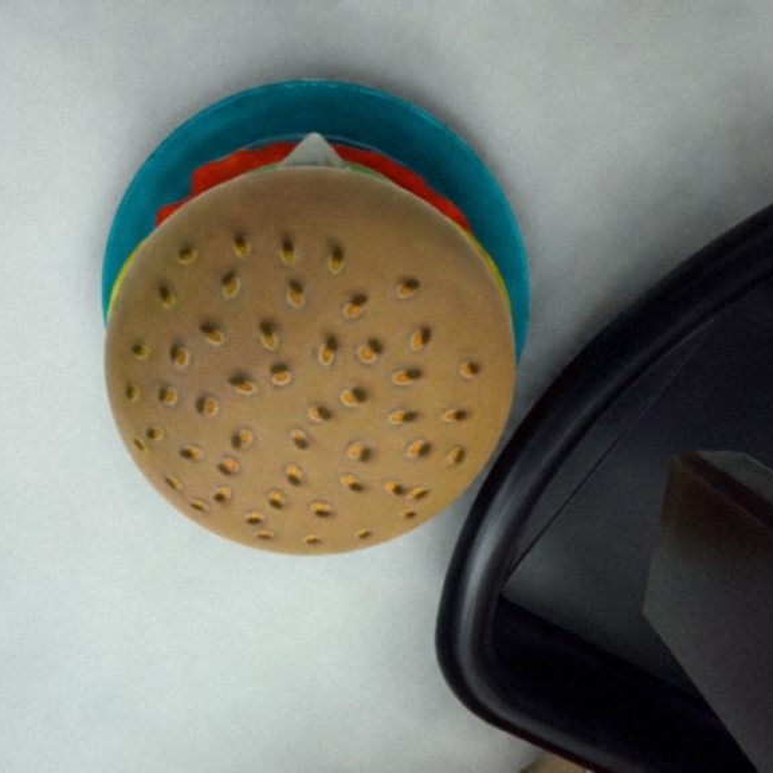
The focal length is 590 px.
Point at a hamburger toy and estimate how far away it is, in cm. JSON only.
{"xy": [388, 342], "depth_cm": 8.0}
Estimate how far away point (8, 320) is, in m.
0.15
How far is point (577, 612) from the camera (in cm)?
17.5
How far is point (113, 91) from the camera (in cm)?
13.1
